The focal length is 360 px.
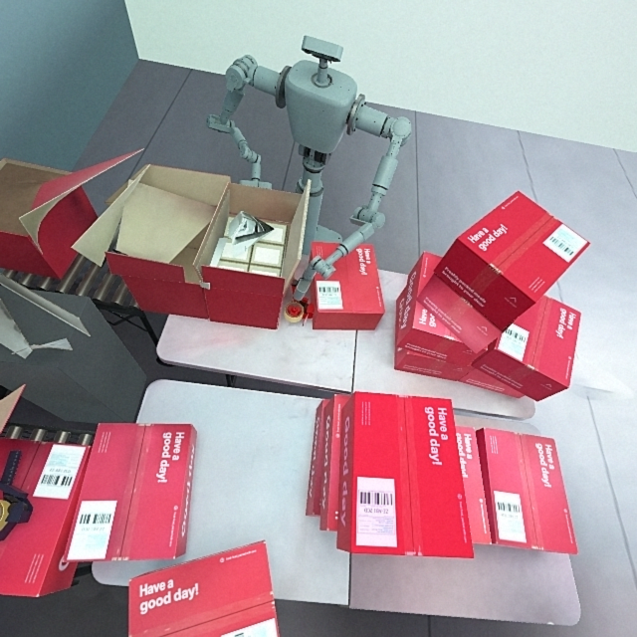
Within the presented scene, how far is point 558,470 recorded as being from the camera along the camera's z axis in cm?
142.7

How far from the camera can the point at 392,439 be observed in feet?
3.320

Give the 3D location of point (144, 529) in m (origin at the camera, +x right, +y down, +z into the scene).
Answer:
(-0.539, 0.653, 1.132)

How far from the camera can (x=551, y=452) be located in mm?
1459

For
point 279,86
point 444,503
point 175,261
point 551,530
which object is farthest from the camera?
point 175,261

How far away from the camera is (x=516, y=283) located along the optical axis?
1.126 m

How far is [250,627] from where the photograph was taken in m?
1.055

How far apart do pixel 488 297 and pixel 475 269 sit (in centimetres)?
10.7

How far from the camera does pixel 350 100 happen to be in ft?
4.971

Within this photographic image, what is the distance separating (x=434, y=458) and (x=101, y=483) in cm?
104.2

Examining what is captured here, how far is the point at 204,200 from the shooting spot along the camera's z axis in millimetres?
1651

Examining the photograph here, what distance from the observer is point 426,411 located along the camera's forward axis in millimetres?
1066

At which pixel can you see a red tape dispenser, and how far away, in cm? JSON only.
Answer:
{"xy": [304, 309], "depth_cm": 178.1}

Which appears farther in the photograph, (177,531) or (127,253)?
(127,253)

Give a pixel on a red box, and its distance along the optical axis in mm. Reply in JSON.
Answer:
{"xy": [143, 488], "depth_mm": 1185}

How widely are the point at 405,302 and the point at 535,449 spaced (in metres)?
0.790

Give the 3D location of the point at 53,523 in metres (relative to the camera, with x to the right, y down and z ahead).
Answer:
(-0.803, 0.619, 1.104)

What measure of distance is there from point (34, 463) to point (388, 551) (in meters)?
1.126

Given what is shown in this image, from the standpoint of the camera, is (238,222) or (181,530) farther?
(238,222)
